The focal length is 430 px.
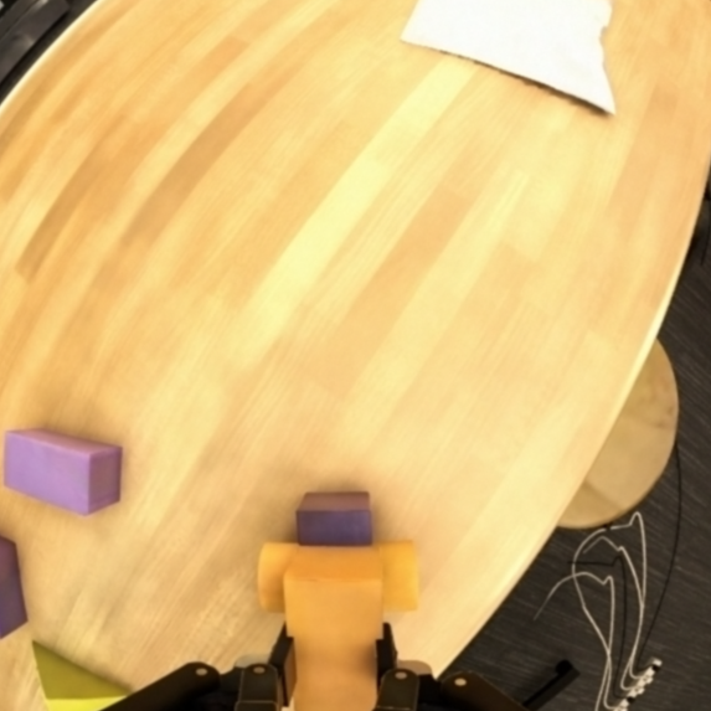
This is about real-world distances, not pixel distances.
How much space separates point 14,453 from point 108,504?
0.071 meters

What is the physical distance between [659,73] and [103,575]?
2.020 ft

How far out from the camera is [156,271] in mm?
250

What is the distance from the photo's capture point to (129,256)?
0.824ft

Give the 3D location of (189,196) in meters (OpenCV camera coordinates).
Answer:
(-0.110, -0.104, 0.254)

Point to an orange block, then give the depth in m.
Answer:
(331, 578), 0.144 m

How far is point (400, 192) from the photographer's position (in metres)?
0.253

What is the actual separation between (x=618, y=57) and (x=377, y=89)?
0.232 meters

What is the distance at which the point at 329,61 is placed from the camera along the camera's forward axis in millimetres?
261

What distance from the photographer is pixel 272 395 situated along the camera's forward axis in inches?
9.60

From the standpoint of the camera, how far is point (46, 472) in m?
0.203

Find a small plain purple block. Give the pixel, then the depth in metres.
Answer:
(89, 462), 0.203 metres

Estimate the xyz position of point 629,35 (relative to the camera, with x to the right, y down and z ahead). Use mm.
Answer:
(262, -305, 266)

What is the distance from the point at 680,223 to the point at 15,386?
0.515 meters

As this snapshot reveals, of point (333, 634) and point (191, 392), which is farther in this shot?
point (191, 392)

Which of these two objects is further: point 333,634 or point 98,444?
point 98,444

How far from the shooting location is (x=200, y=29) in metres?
0.266

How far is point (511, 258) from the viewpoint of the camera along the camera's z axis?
24.9 centimetres

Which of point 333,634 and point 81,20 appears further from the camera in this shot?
point 81,20
